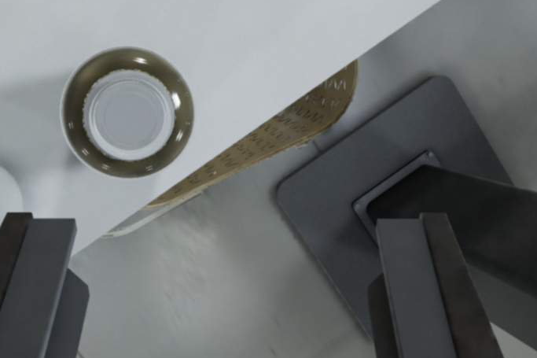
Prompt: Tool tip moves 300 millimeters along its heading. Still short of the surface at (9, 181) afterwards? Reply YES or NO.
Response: NO

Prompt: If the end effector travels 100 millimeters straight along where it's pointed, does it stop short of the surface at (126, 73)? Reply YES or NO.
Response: NO

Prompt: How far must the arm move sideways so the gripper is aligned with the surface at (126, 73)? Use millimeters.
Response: 31 millimeters to the left

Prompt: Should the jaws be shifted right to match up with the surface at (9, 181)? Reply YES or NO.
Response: NO

